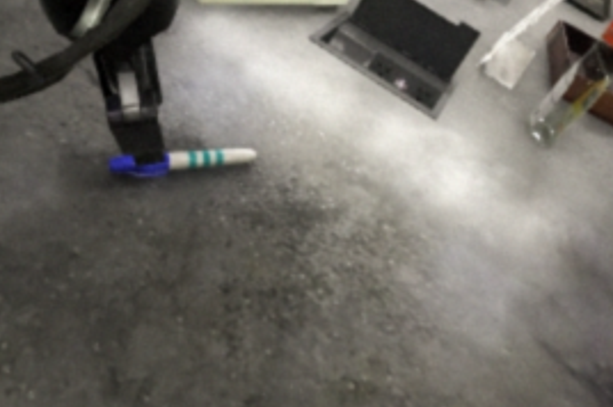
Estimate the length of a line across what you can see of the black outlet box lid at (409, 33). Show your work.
True size ≈ 8.6 cm
Edge pixels: (398, 52), (426, 6)
Size in pixels = sqrt((426 - 398)^2 + (52 - 6)^2) = 54 px
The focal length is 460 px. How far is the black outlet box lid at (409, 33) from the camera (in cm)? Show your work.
Distance = focal length * true size / size in pixels = 460 * 8.6 / 54 = 73.3 cm
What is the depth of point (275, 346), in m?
0.374
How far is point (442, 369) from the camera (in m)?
0.414
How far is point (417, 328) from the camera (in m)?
0.433
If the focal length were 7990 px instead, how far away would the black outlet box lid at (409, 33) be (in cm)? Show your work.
Distance = focal length * true size / size in pixels = 7990 * 8.6 / 54 = 1272.5 cm
